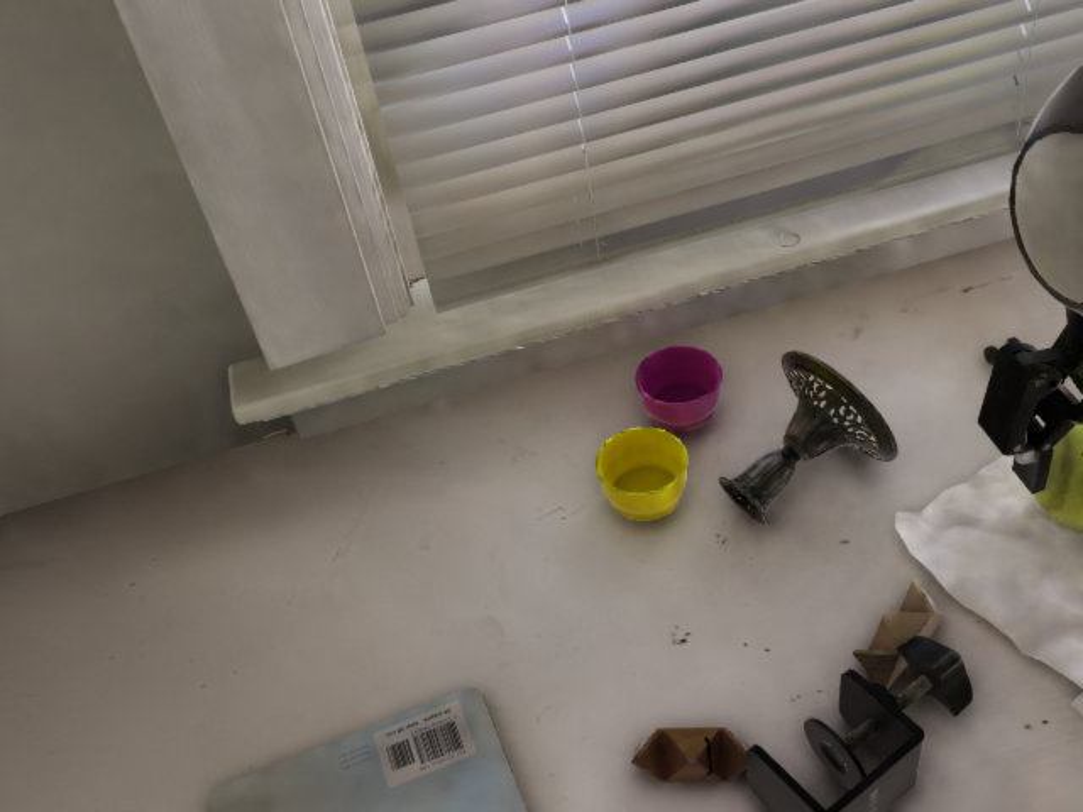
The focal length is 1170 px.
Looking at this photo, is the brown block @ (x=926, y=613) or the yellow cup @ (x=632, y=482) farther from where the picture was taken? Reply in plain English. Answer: It's the yellow cup.
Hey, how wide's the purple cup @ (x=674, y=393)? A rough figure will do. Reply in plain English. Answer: Something like 6 cm.
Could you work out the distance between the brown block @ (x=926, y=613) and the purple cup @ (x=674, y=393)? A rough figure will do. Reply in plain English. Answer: 25 cm
